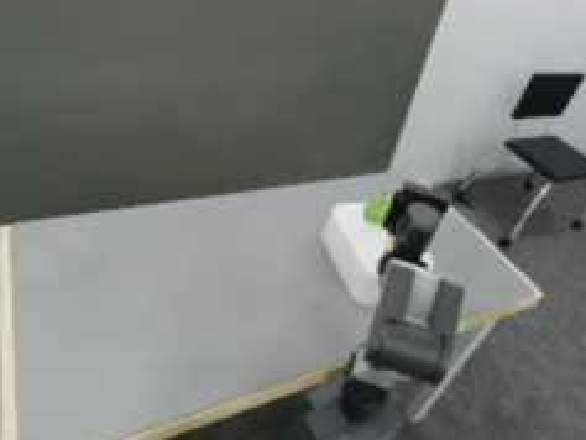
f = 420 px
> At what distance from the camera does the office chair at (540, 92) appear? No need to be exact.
242 cm.
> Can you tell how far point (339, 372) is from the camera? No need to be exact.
86 cm.
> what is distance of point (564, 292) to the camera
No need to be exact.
226 cm.
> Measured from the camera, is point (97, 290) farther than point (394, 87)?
No.
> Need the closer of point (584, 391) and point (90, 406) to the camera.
Point (90, 406).
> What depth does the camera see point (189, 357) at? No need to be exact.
82 cm.
